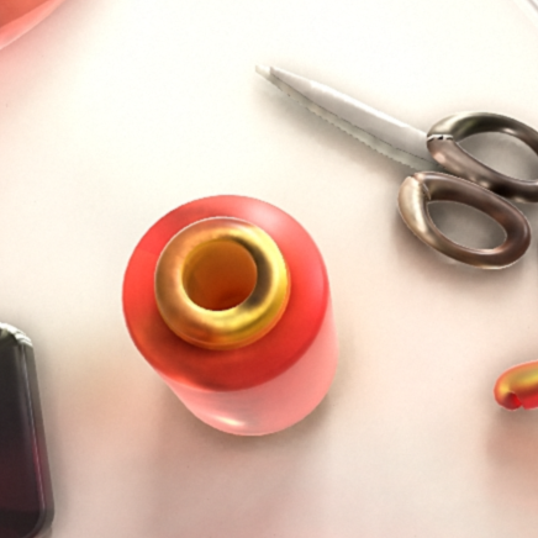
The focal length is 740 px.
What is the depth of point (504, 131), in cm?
30.6
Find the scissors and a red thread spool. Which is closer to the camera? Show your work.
Scissors: pixel (444, 159), depth ≈ 29.9 cm
Red thread spool: pixel (264, 330), depth ≈ 19.3 cm
Compare the depths: 19.3 < 29.9
Answer: red thread spool
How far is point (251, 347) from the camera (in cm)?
19.3
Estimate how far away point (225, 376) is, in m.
0.19
